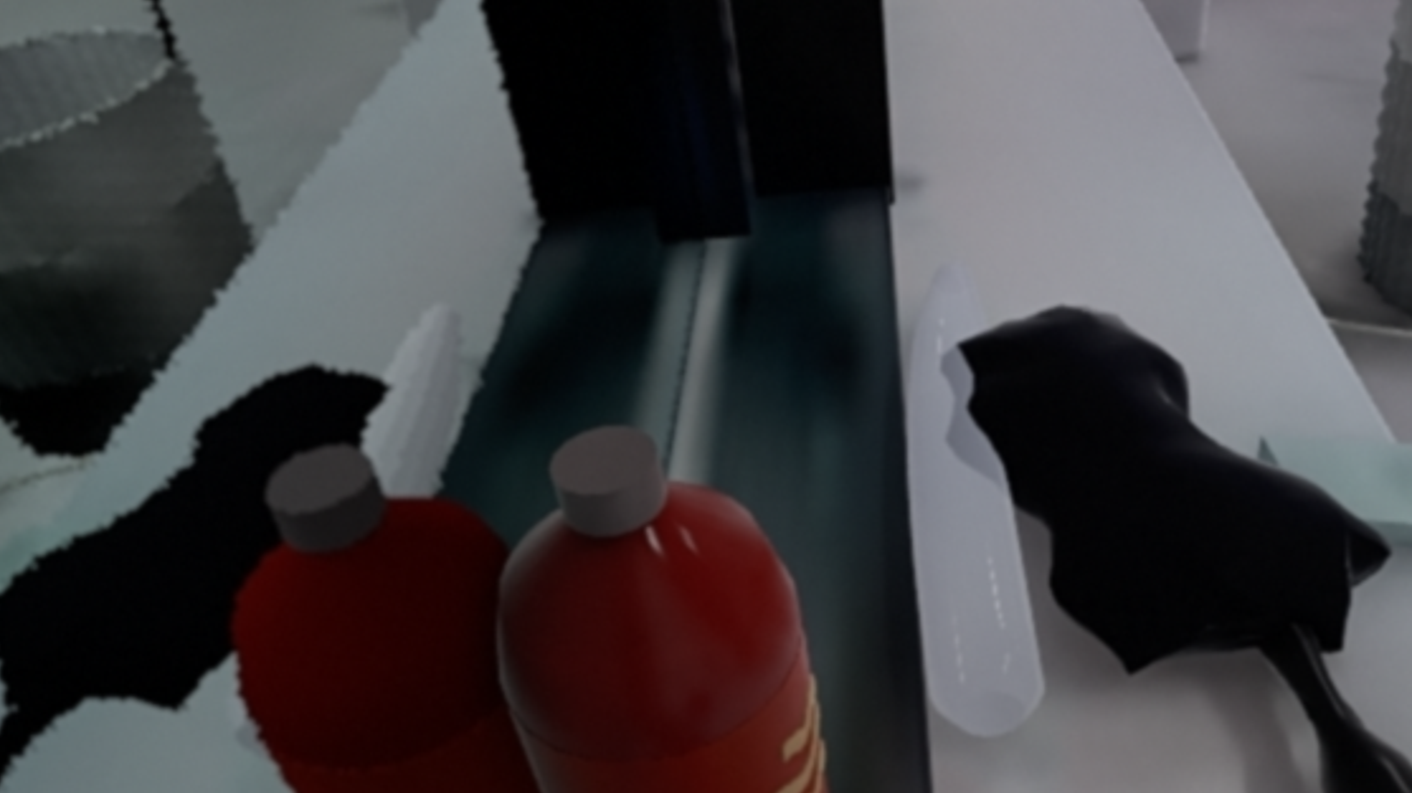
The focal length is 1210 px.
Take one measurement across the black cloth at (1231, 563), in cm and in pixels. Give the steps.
Actual size ≈ 11.7 cm
Edge pixels: (1140, 671), (1305, 477)
Apparent size = √((1305 - 1140)² + (671 - 477)²) = 255 px
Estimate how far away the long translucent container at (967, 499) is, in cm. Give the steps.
Actual size ≈ 4.8 cm
Edge pixels: (910, 508), (1008, 493)
Apparent size = √((1008 - 910)² + (508 - 493)²) = 99 px
Depth = focal length · actual size / apparent size = 1210 · 4.8 / 99 = 58.7 cm
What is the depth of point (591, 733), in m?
0.355
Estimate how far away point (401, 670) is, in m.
0.308
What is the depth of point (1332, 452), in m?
0.611
